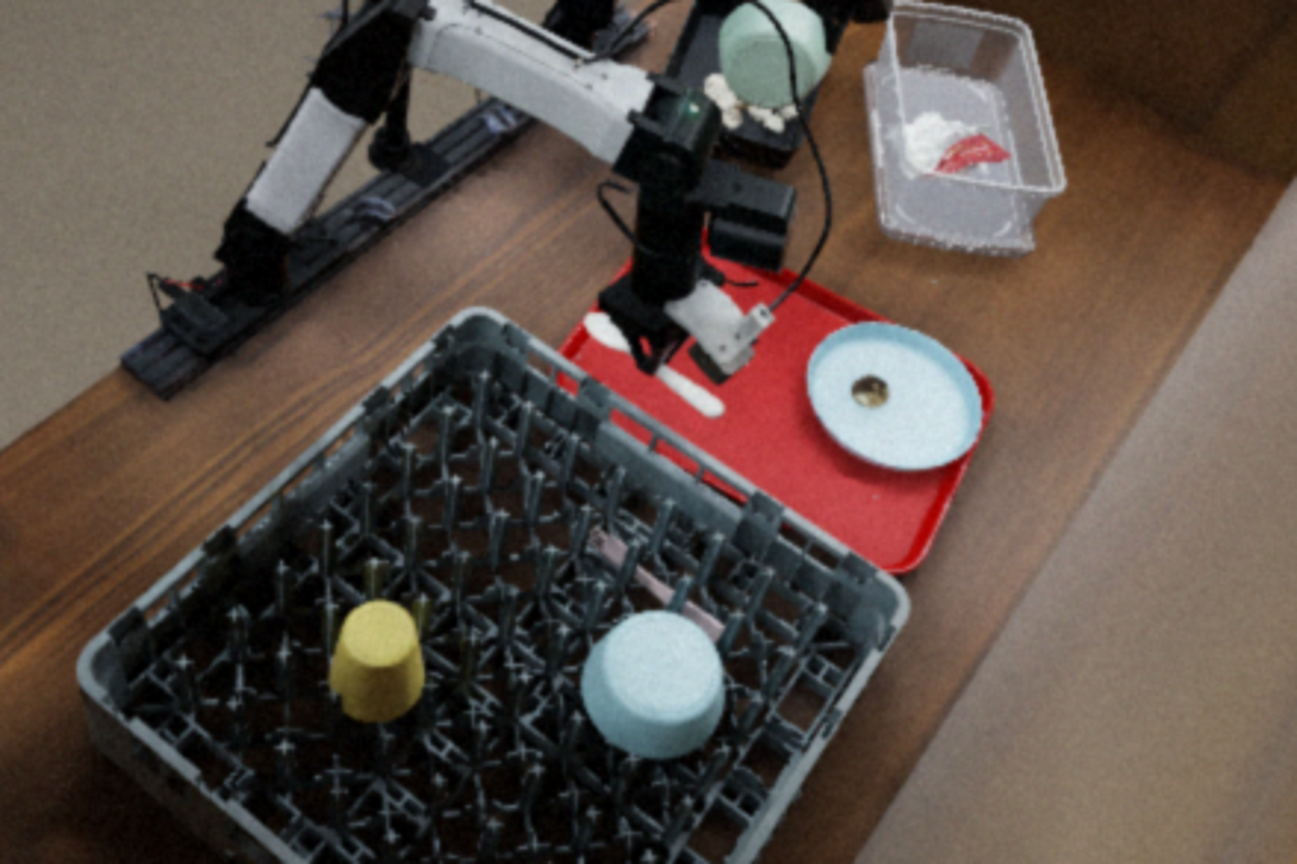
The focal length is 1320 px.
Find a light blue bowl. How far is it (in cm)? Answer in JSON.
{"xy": [644, 694], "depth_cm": 104.6}
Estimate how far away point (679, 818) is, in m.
1.020
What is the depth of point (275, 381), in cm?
129.9
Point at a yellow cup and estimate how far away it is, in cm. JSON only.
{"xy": [384, 653], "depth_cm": 101.2}
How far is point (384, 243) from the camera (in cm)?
143.3
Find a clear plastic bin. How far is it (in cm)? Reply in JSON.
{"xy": [974, 45], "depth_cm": 170.8}
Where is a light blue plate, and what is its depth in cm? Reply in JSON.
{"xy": [935, 390], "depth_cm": 140.4}
